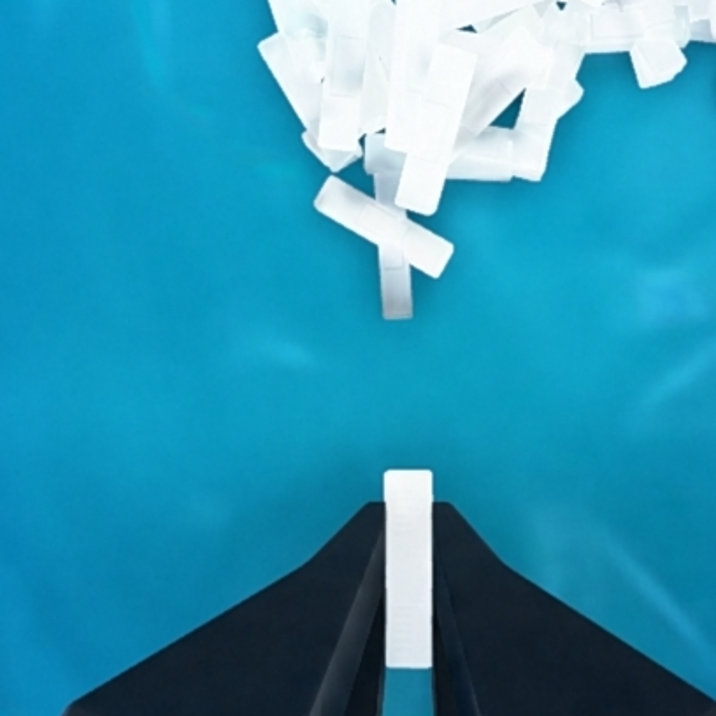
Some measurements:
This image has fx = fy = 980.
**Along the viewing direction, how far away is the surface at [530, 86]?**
I'd estimate 0.187 meters.

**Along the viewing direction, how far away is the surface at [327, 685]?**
I'd estimate 0.081 meters.

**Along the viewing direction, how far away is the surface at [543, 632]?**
I'd estimate 0.088 meters.

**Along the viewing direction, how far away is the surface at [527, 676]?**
I'd estimate 0.078 meters.

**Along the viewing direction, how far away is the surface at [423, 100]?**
I'd estimate 0.178 meters.

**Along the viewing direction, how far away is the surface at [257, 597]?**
I'd estimate 0.100 meters.

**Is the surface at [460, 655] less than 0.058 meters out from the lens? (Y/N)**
N

